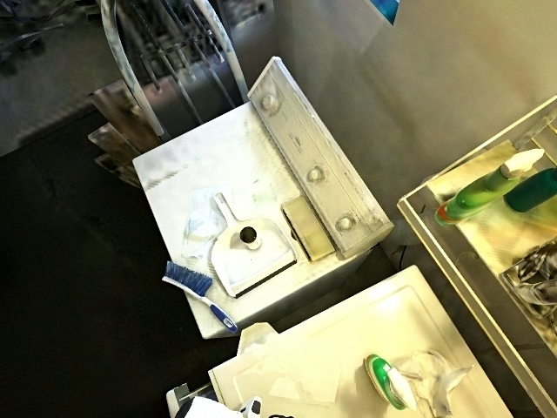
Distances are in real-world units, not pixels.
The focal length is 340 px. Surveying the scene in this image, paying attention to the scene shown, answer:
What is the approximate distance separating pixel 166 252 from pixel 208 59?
1.20 meters

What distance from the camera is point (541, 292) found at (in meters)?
0.54

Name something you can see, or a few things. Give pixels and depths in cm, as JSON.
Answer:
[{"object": "white plastic scoop", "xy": [239, 277], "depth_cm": 109.3}, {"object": "brush", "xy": [179, 277], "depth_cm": 107.9}, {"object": "crumpled white paper", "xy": [438, 375], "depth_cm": 85.4}, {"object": "green spray bottle", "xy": [485, 192], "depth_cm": 59.1}, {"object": "flat paper towel", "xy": [310, 361], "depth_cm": 91.4}, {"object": "beige rectangular slab", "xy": [315, 243], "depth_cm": 109.1}]

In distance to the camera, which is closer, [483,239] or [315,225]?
[483,239]

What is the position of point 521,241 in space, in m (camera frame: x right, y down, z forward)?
(0.496, 0.067, 0.690)

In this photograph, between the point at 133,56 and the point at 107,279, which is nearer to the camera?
the point at 133,56

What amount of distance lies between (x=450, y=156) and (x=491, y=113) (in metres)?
0.22

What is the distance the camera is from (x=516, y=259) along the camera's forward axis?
68.0cm

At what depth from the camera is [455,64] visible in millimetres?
803

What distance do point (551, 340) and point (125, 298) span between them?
2063 mm

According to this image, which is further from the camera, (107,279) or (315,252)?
(107,279)

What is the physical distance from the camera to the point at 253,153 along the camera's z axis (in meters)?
1.24

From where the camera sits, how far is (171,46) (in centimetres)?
132.0

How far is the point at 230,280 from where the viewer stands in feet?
3.58

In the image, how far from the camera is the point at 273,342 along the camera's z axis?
93.7 centimetres

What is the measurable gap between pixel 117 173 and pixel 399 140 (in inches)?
48.61

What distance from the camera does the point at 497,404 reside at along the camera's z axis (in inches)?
32.96

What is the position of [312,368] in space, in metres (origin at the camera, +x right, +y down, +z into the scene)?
(0.090, 0.428, 0.908)
